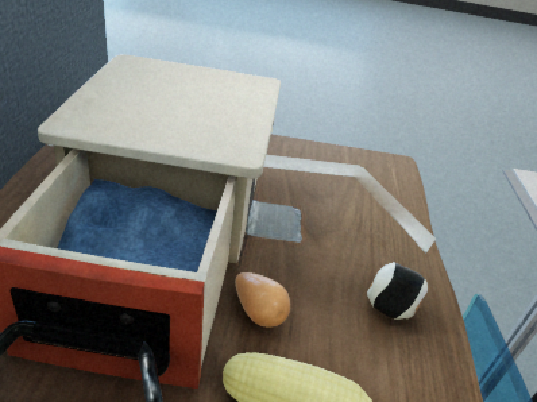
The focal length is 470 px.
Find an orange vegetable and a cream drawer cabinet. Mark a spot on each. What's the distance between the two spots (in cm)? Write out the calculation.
Orange vegetable: pixel (266, 305), depth ≈ 31.0 cm
Cream drawer cabinet: pixel (165, 115), depth ≈ 34.5 cm
Gap in the image plane ≈ 15.3 cm
Depth gap = 34.5 - 31.0 = 3.5 cm
Straight-line distance = sqrt(gap in the image plane^2 + depth gap^2) = sqrt(15.3^2 + 3.5^2) = 15.7 cm
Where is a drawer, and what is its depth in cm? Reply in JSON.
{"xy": [89, 312], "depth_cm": 24.9}
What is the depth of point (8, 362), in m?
0.282
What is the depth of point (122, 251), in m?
0.302
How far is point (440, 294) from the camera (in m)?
0.383
